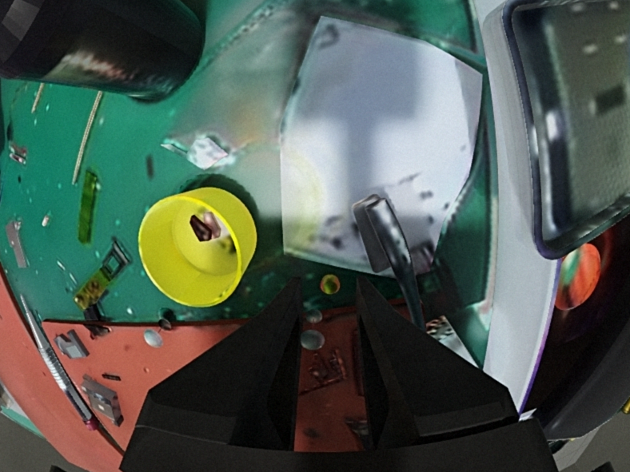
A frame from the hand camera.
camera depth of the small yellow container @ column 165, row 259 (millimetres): 110
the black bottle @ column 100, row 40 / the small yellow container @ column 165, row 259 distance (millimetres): 83
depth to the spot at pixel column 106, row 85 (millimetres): 69
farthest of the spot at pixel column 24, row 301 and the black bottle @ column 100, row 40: spot at pixel column 24, row 301
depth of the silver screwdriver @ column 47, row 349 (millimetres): 152
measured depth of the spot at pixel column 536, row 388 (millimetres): 108
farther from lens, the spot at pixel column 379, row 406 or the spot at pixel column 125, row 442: spot at pixel column 125, row 442
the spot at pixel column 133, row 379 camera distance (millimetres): 147
